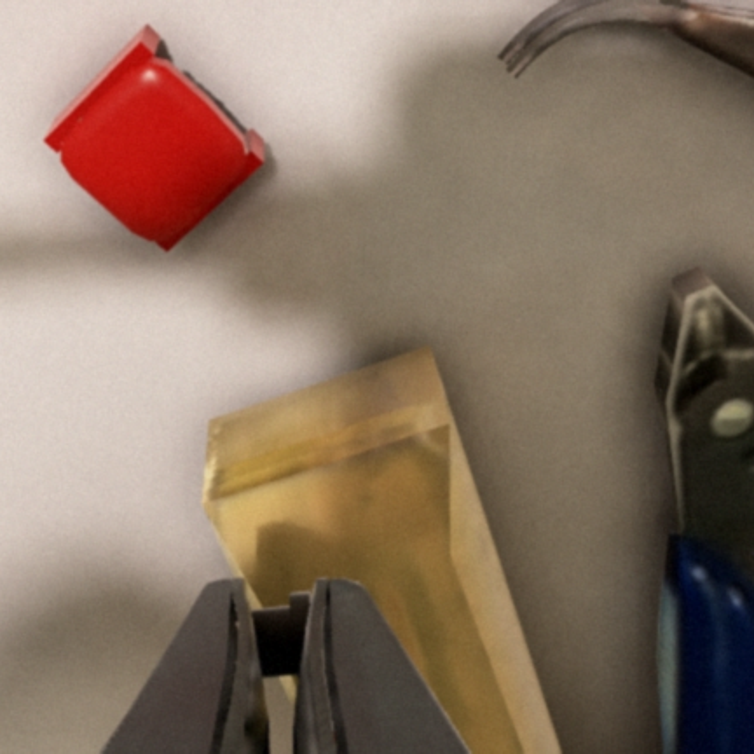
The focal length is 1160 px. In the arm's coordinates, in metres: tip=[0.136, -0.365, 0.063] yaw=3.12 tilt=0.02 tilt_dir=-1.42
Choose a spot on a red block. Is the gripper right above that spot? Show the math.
Red block: pixel (171, 131)
Going straight down, the gripper lands at: (272, 390)
Gap right in the picture ≈ -0.010 m
Gap up in the picture ≈ 0.035 m
Picture right, in the arm's axes = (cos(yaw), sin(yaw)) = (cos(3.12), sin(3.12)) = (-1.000, 0.022)
Picture up, in the arm's axes = (-sin(yaw), cos(yaw)) = (-0.022, -1.000)
Move = gap right × picture right + gap up × picture up = -0.010 × (-1.000, 0.022) + 0.035 × (-0.022, -1.000) = (0.009, -0.035) m
Target = tip + move = (0.136, -0.365) + (0.009, -0.035) = (0.145, -0.400) m
Distance to move = √(0.009² + (-0.035)²) = 0.036 m
Lined up (within 0.02 m)? 0.036 ≥ 0.02, so no
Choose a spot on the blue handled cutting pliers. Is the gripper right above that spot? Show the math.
Blue handled cutting pliers: pixel (730, 707)
Going straight down, the gripper lands at: (272, 390)
Gap right in the picture ≈ 0.059 m
Gap up in the picture ≈ -0.044 m
Picture right, in the arm's axes = (cos(yaw), sin(yaw)) = (cos(3.12), sin(3.12)) = (-1.000, 0.022)
Picture up, in the arm's axes = (-sin(yaw), cos(yaw)) = (-0.022, -1.000)
Move = gap right × picture right + gap up × picture up = 0.059 × (-1.000, 0.022) + (-0.044) × (-0.022, -1.000) = (-0.058, 0.045) m
Target = tip + move = (0.136, -0.365) + (-0.058, 0.045) = (0.078, -0.320) m
Distance to move = √((-0.058)² + 0.045²) = 0.073 m
Lined up (within 0.02 m)? 0.073 ≥ 0.02, so no
